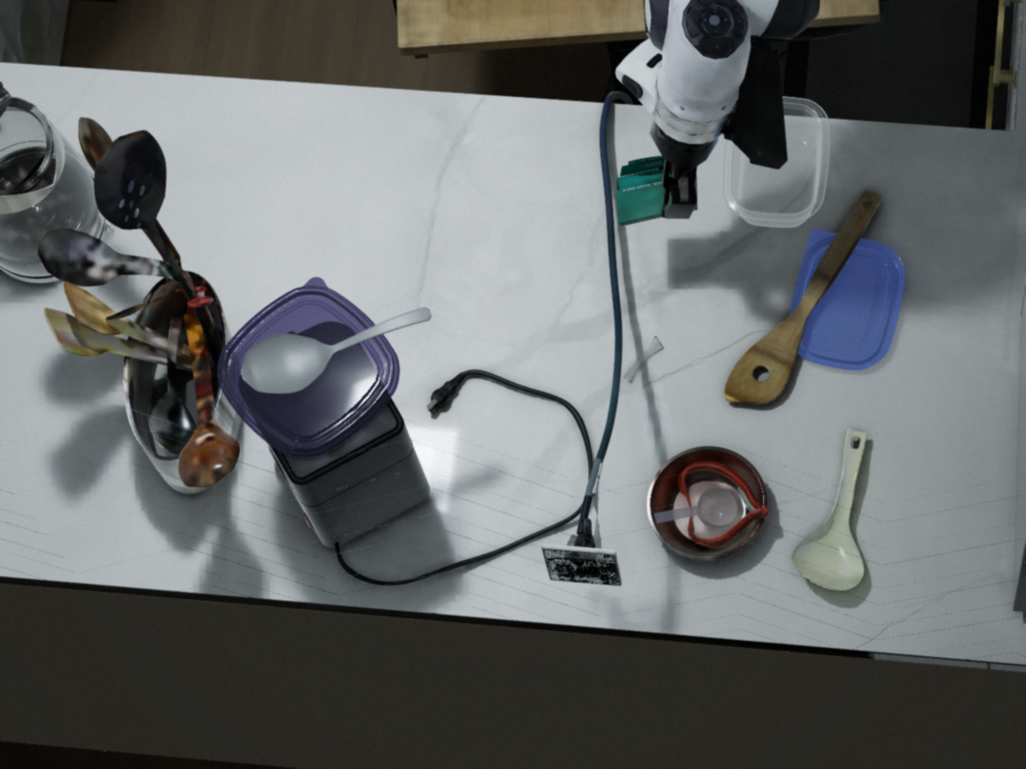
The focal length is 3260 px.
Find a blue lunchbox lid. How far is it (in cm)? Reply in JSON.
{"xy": [861, 322], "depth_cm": 371.6}
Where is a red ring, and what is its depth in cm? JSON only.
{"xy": [763, 513], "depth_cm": 362.5}
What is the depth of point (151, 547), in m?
3.709
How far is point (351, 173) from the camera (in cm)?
384.0
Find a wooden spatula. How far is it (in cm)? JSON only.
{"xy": [777, 346], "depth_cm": 370.7}
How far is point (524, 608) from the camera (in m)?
3.648
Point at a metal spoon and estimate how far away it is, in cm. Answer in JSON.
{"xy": [260, 369], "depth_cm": 348.0}
